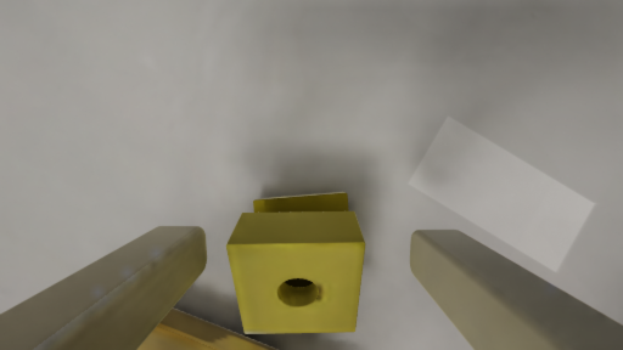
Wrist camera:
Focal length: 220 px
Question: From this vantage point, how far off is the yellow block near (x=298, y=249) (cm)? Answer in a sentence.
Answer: Relative to the camera, the yellow block near (x=298, y=249) sits at a depth of 8.0 centimetres.

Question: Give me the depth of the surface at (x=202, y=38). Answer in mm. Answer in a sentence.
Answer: The surface at (x=202, y=38) lies at roughly 130 millimetres from the camera.

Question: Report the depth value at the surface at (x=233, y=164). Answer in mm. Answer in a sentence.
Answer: The surface at (x=233, y=164) appears at a camera distance of 128 millimetres.

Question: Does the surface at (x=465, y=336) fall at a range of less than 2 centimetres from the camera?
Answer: no

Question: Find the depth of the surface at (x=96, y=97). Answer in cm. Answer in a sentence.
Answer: The surface at (x=96, y=97) lies at roughly 12.9 centimetres from the camera.

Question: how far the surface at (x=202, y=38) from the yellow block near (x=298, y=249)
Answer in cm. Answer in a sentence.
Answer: Taking depth into account, the surface at (x=202, y=38) and the yellow block near (x=298, y=249) are 13.1 centimetres apart.

